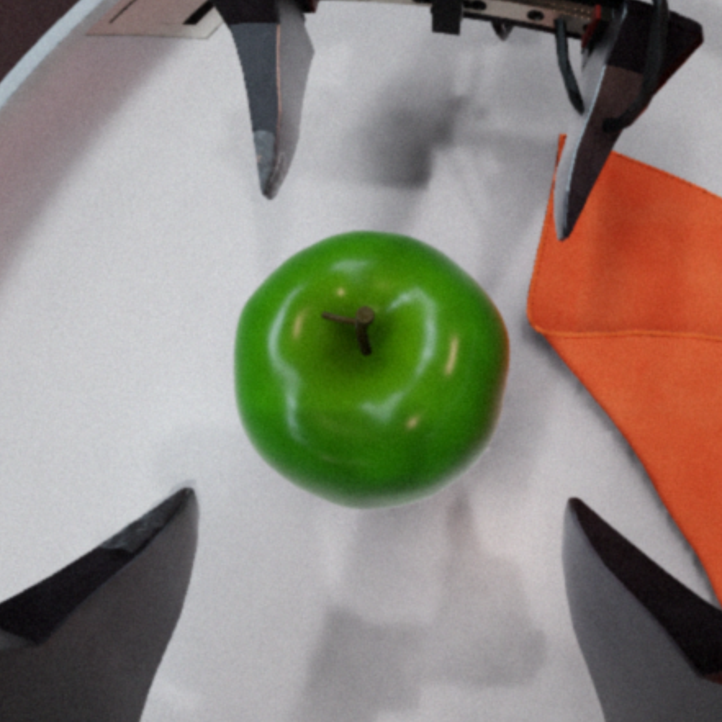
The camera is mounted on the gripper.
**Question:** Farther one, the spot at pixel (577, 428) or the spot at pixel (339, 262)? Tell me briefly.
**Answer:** The spot at pixel (577, 428) is deeper.

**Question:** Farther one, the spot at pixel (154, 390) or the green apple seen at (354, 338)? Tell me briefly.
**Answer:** The spot at pixel (154, 390) is deeper.

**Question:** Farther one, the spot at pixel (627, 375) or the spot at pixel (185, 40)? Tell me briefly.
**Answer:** The spot at pixel (185, 40) is deeper.

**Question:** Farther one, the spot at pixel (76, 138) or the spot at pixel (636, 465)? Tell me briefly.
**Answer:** The spot at pixel (76, 138) is deeper.

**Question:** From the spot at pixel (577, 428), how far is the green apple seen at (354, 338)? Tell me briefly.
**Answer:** Around 4.2in, point to point.

